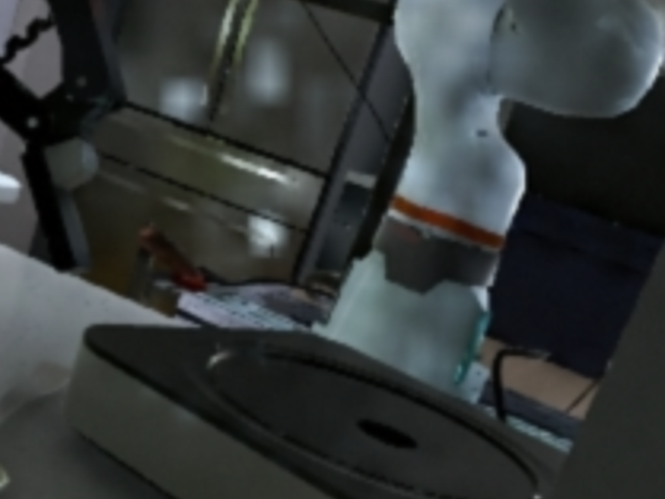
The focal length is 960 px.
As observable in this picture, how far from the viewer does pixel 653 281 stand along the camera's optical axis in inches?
8.83

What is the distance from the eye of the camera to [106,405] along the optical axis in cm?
30.1

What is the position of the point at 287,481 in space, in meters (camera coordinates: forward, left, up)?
(0.264, 0.012, -0.065)

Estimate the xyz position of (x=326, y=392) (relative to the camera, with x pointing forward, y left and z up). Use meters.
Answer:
(0.366, 0.003, -0.055)

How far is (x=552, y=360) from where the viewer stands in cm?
157.6

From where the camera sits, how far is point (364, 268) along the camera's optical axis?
969 mm

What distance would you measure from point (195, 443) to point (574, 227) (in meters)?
1.330

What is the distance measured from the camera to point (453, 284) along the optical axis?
0.924 m

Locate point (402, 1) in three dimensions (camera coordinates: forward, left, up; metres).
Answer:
(0.962, -0.063, 0.232)

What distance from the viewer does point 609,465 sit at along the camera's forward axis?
22.5cm

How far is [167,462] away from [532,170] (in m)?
1.381

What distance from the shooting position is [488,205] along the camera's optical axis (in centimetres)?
91.7

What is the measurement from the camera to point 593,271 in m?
1.541

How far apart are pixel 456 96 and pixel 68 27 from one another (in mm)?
673

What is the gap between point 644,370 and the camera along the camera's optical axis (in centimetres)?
22.3

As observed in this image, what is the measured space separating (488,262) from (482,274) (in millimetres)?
13
